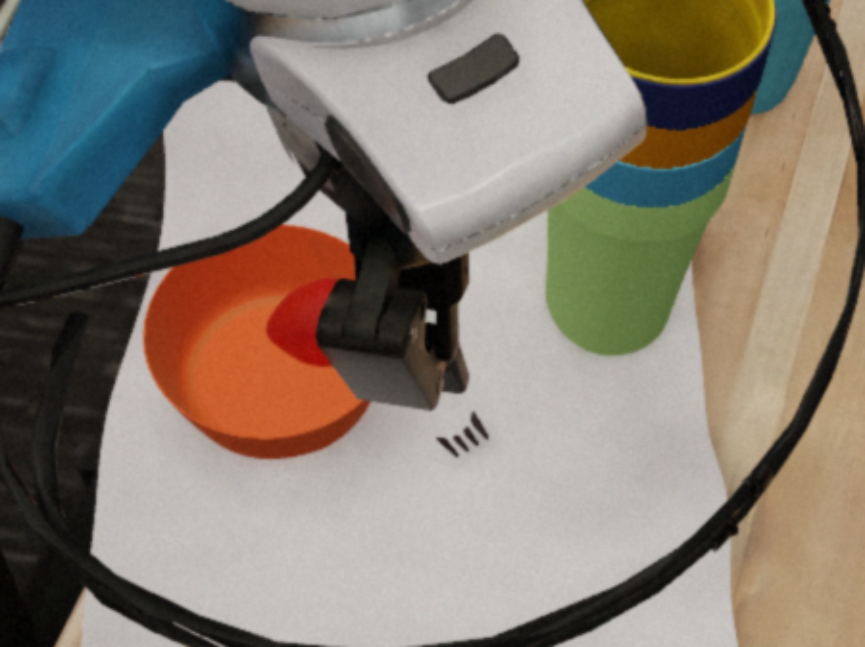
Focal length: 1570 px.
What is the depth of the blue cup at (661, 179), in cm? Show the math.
True size ≈ 6.3 cm
Edge pixels: (601, 196), (738, 159)
Size in pixels = √((738 − 601)² + (196 − 159)²) = 142 px
Distance = focal length × true size ÷ size in pixels = 1570 × 6.3 ÷ 142 = 69.7 cm
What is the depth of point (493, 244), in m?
0.830
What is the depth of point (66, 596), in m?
1.649
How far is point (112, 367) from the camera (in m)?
1.904
